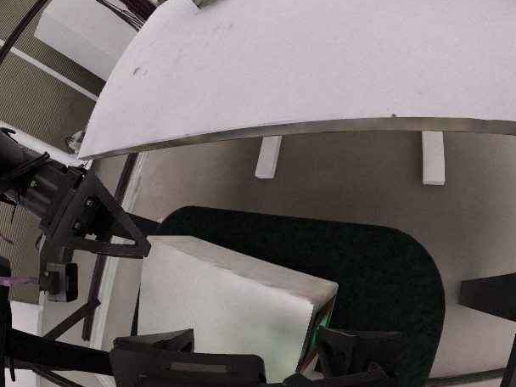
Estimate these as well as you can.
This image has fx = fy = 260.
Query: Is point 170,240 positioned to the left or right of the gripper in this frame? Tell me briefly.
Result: Hmm, left.
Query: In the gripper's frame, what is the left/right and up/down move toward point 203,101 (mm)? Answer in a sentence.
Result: Move the gripper 53 mm left and 207 mm up.
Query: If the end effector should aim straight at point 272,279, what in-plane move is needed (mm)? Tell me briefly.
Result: Roughly 14 mm right and 37 mm up.
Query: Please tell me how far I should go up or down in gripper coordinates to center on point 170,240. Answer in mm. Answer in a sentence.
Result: The TCP, moving up or down in gripper coordinates to center on point 170,240, needs to go 55 mm up.
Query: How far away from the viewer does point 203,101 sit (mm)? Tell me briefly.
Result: Around 270 mm.
